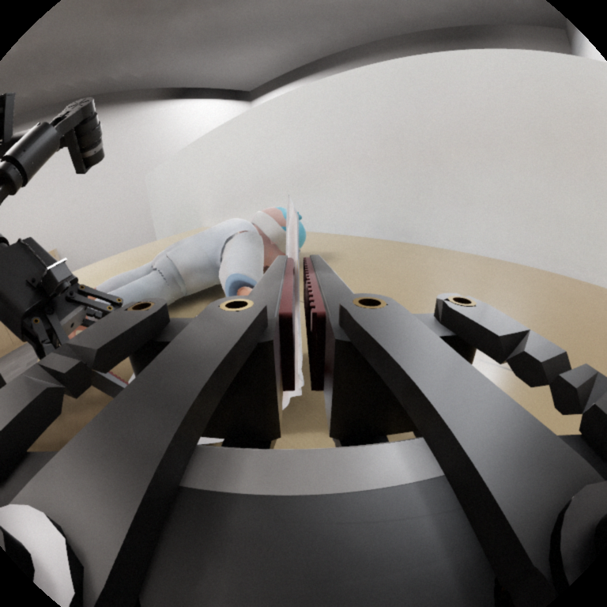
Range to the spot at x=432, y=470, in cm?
1.8 cm.
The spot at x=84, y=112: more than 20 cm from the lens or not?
Yes.
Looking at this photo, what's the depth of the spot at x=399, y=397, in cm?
2.7 cm.
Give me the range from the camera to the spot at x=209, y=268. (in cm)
41.9 cm.
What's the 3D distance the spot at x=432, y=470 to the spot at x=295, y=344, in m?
0.135 m.
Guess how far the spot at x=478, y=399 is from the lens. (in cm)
2.0 cm.
